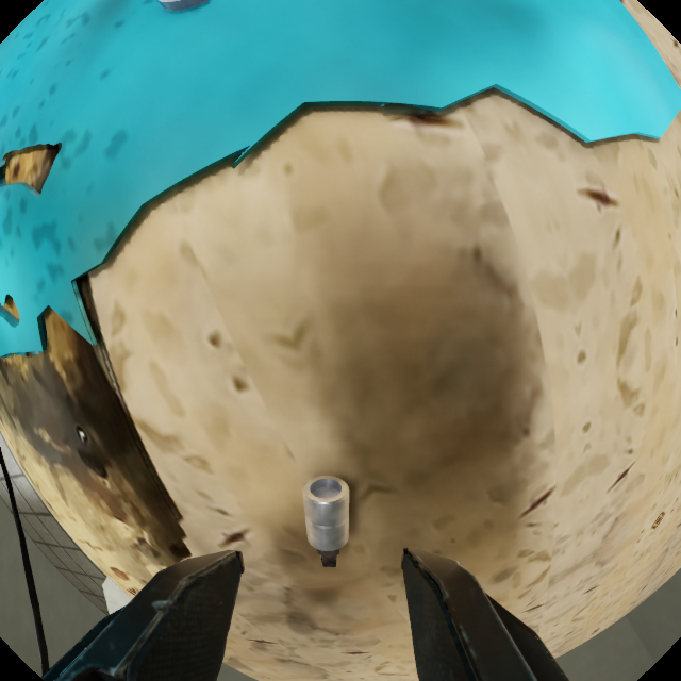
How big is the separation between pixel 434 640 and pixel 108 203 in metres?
0.114

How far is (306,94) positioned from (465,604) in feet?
0.327

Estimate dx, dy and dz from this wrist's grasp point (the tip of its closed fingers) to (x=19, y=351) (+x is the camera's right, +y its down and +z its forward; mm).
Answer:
(-108, -51, 2)

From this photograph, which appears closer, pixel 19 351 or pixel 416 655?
pixel 416 655

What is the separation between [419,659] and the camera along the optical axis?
36 mm

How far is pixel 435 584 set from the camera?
40mm

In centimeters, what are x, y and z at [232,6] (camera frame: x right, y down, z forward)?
(-2.9, -9.0, 4.5)

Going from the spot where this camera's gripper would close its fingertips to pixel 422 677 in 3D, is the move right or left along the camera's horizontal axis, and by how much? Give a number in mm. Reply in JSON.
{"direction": "right", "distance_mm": 21}

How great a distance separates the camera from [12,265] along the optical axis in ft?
0.199

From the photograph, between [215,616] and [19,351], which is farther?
[19,351]

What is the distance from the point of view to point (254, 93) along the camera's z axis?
53 millimetres

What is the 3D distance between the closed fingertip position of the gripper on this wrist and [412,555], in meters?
0.024

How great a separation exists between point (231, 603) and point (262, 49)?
0.131m

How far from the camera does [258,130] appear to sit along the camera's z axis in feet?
0.182

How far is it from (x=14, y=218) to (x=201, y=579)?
12.1 cm

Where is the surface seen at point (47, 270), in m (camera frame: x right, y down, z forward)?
(-0.087, -0.021, 0.062)

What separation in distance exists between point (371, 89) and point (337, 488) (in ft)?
0.319

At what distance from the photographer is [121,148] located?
0.055m

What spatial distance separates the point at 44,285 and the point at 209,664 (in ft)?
0.348

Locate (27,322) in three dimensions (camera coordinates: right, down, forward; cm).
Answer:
(-10.3, -0.6, 6.5)

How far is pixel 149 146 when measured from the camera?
0.055 metres

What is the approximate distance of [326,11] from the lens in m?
0.047

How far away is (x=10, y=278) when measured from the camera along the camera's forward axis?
0.062m
